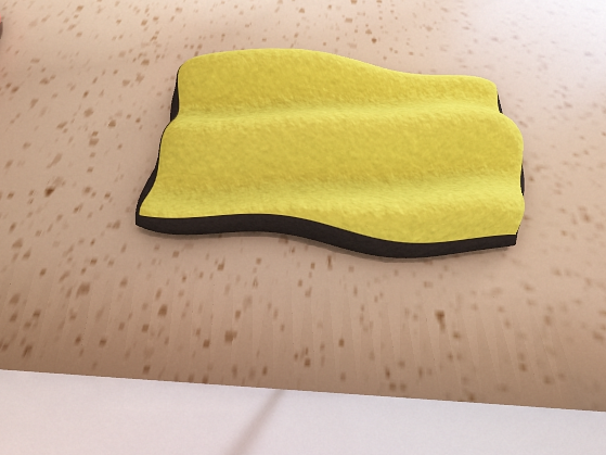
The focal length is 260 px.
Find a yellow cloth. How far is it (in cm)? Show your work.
Location: (415, 148)
Endpoints: (162, 133), (523, 172)
Apparent span = sqrt((523 - 162)^2 + (172 - 133)^2) = 363 px
True span: about 24.3 cm
Distance = focal length * true span / apparent span = 260 * 24.3 / 363 = 17.4 cm
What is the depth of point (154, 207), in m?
0.16
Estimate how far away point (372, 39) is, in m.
0.24
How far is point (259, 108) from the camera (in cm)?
19.2
